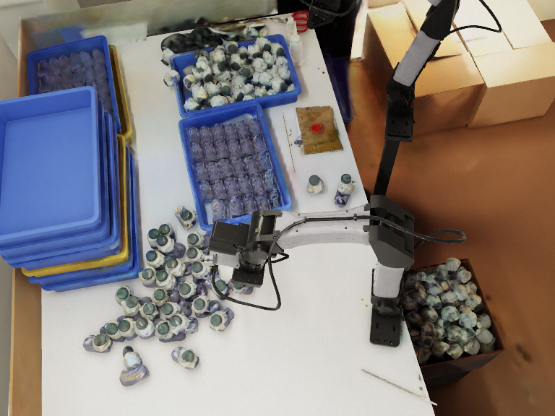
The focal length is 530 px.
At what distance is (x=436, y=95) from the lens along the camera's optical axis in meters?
2.27

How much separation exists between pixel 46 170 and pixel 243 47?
75.2 centimetres

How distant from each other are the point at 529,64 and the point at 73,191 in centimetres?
200.2

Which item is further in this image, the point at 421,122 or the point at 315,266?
the point at 421,122

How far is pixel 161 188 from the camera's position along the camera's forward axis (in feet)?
4.99

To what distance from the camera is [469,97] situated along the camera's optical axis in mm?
2338

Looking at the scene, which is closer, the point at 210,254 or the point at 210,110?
the point at 210,254

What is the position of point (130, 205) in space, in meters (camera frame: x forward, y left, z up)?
(1.379, 0.381, 0.007)

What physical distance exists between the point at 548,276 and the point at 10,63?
2197mm

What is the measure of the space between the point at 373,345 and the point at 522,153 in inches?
61.88

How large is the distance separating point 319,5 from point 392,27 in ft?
4.14

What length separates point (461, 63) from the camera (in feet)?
7.61

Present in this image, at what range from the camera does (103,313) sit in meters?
1.35

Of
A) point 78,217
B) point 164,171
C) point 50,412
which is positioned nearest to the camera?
point 78,217

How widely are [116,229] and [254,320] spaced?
0.41 meters

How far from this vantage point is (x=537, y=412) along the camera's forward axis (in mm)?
1909

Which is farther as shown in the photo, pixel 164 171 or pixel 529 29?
pixel 529 29

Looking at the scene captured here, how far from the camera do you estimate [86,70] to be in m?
1.64

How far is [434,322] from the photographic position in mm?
1604

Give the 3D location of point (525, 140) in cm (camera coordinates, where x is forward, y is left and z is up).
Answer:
(247.5, -115.3, 31.4)

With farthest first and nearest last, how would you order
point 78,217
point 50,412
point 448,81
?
point 448,81, point 50,412, point 78,217

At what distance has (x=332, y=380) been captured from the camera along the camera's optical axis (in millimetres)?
1248

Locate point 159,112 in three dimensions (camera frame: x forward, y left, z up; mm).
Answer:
(1656, 367, 298)
